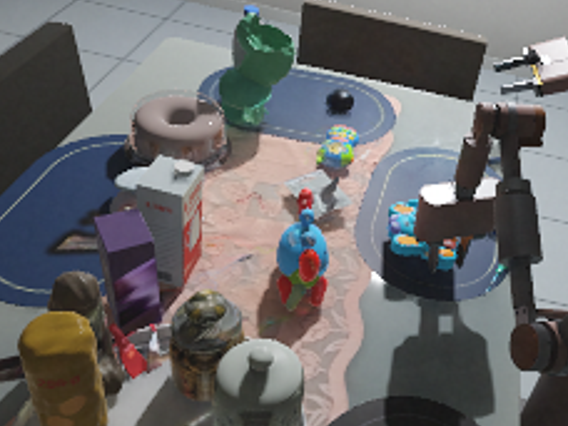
How far back is the cake container seen at <168, 133> relative to the yellow packet seen at <63, 422>, as seen by the camera? No need to be exact. Reply in plain English.
How much farther the cake container seen at <168, 133> is than the yellow packet seen at <63, 422> from the camera: 0.42 meters.
At what distance from the camera does the purple carton seen at <130, 240> appear? No need to be exact. Reply in plain English.
The depth at the purple carton seen at <130, 240> is 0.96 meters.
What is the distance between the camera and the spot at pixel <477, 210>? No need to be exact. Reply in plain English.
The spot at pixel <477, 210> is at a depth of 1.02 meters.
How distant is the purple carton seen at <130, 240> from the cake container seen at <168, 133>? No need to be exact. Reply in plain English.
The distance of the cake container seen at <168, 133> from the purple carton seen at <130, 240> is about 0.37 meters.
0.7 meters — is the spot at pixel <330, 195> closer than that to the camera? Reply YES or NO.
NO.
